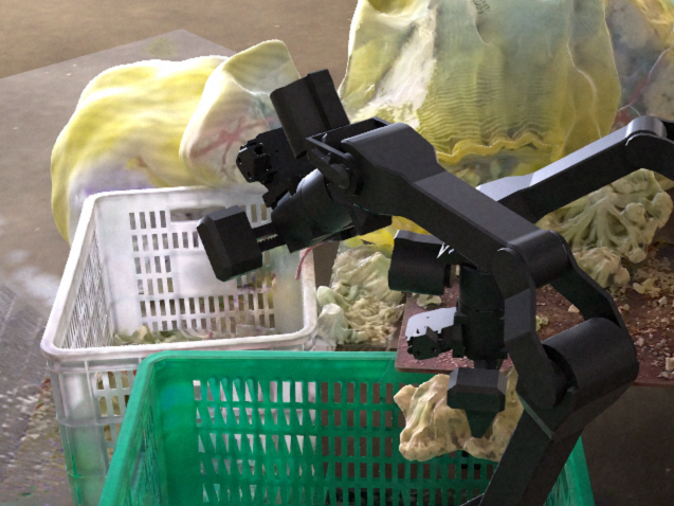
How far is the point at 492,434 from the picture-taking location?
4.959 ft

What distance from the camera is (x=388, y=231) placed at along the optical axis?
183.0 cm

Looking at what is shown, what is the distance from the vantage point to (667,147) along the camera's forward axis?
128.5cm

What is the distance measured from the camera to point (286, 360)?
5.477ft

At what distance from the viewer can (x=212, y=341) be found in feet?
5.609

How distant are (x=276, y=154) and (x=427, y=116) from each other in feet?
1.928

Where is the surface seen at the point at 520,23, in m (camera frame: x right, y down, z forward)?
(0.256, -0.320, 1.870)

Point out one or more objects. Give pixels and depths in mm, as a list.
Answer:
- green plastic basket (177,443): 1736 mm
- white crate (77,337): 1893 mm

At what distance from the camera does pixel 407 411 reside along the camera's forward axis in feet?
5.146

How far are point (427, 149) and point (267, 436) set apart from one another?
72.6 cm

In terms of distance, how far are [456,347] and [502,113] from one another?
49.8 centimetres

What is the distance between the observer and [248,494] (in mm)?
1772

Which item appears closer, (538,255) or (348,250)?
(538,255)

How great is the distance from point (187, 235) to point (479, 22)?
598 mm

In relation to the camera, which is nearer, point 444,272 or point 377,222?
point 377,222

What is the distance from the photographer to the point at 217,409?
1708mm

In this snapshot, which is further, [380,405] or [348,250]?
[348,250]

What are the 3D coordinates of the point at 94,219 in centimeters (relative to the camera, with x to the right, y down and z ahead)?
(-38.3, -5.3, 211.4)
